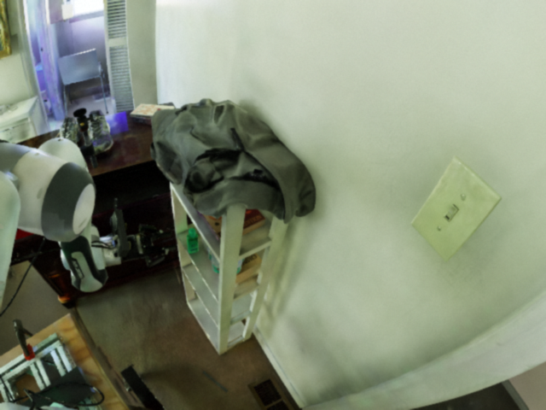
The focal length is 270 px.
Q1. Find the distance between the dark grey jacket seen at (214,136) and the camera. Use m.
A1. 0.559 m

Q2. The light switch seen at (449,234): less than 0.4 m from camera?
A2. yep

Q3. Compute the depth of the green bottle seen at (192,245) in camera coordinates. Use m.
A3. 0.843 m

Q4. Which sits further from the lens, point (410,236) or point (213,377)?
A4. point (213,377)

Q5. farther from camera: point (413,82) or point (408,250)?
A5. point (408,250)

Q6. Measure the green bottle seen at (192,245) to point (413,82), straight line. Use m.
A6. 0.760 m

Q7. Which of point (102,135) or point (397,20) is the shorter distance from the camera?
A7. point (397,20)

